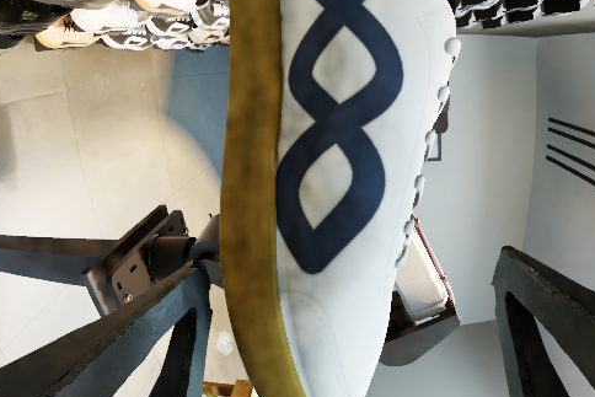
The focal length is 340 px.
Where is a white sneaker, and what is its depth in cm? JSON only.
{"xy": [358, 1], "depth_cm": 10.5}
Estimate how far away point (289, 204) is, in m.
0.10
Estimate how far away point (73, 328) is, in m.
0.81
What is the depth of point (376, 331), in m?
0.11
